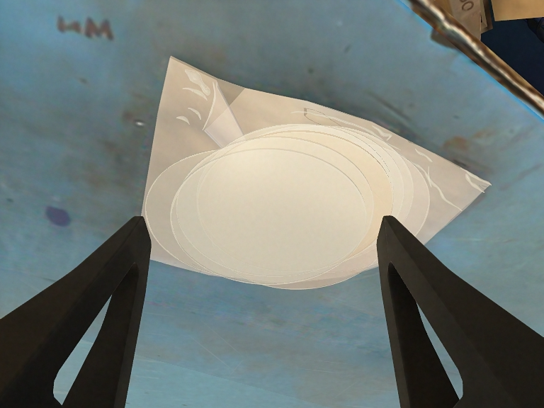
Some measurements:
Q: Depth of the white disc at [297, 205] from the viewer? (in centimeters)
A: It's about 13.6 centimeters away.
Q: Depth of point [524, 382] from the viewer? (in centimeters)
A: It's about 6.9 centimeters away.
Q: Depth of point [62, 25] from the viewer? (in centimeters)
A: It's about 10.9 centimeters away.
